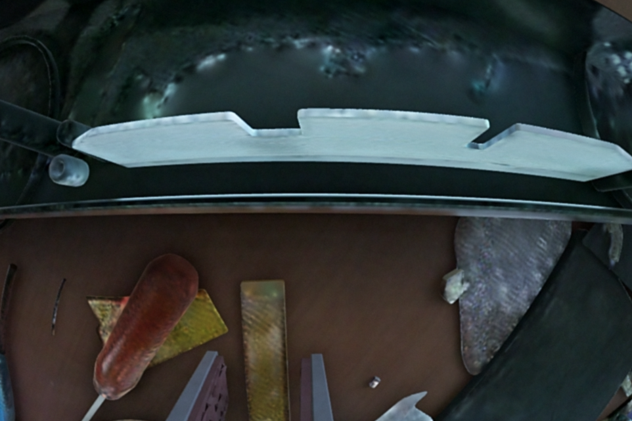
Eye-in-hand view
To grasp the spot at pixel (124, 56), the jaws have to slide left.
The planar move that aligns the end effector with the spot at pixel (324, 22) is 1 in to the right and 4 in up.
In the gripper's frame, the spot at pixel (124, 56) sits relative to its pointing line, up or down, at 4 in up.
